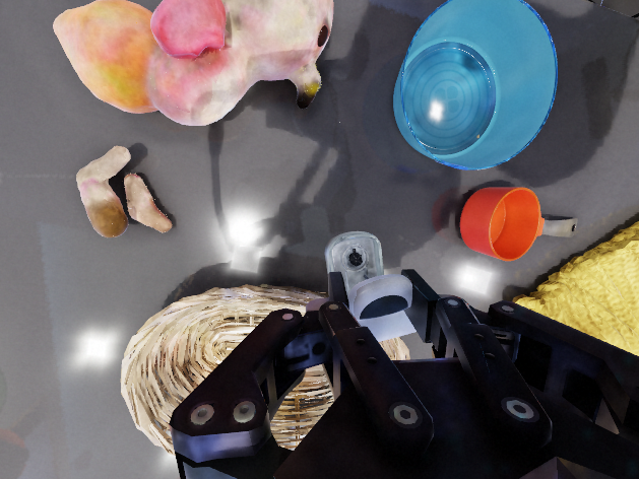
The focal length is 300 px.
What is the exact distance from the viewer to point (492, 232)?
293mm

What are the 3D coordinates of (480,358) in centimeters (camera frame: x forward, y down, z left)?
(8.4, 3.3, -4.4)

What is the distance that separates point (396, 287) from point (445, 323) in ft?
0.110

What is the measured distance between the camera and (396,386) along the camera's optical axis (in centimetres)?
7.4

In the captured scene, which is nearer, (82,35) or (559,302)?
(82,35)

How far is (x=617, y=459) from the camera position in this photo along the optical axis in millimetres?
64

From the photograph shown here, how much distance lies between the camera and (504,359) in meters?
0.083

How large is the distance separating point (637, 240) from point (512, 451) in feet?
1.125

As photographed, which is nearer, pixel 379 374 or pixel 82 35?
pixel 379 374

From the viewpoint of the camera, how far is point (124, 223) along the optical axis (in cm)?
21.7

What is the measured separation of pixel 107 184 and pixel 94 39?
0.316 ft

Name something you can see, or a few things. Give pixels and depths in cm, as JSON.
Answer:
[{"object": "orange pink plush toy", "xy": [147, 49], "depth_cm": 17.3}, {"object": "red measuring cup", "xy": [498, 211], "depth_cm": 29.0}]

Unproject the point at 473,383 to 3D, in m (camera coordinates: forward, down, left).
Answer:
(0.080, 0.038, -0.040)

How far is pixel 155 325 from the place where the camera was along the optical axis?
8.35 inches

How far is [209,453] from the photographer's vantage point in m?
0.069

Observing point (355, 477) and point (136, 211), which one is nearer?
point (355, 477)

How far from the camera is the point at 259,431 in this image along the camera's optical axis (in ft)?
0.231
